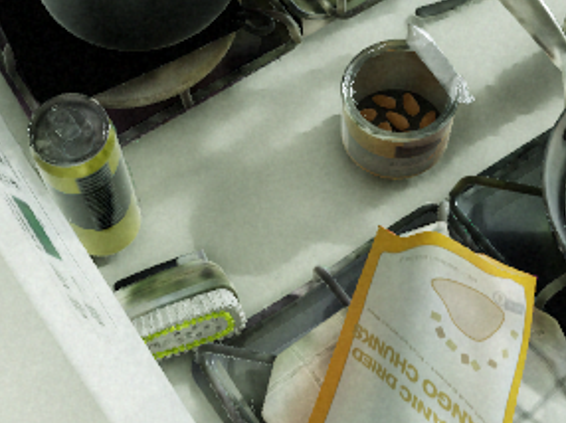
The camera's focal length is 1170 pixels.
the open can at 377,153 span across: 10 cm
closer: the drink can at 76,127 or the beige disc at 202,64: the drink can
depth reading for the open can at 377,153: 84 cm
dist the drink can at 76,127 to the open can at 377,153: 23 cm
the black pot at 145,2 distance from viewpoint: 81 cm
